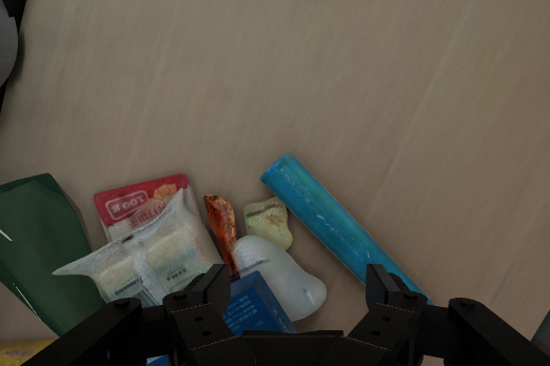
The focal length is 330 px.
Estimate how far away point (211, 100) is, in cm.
36.4
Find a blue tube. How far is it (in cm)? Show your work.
Pixel: (293, 192)
Endpoints: (334, 255), (362, 227)
Apparent span = sqrt((362 - 334)**2 + (255 - 227)**2) = 40 px
Actual span ~ 4.4 cm
Depth = focal length * actual span / apparent span = 330 * 4.4 / 40 = 36.3 cm
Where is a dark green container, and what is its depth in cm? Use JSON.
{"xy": [25, 221], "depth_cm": 31.1}
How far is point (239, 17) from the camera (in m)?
0.347
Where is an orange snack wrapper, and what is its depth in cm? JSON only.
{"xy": [226, 238], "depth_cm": 36.1}
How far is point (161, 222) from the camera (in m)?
0.364
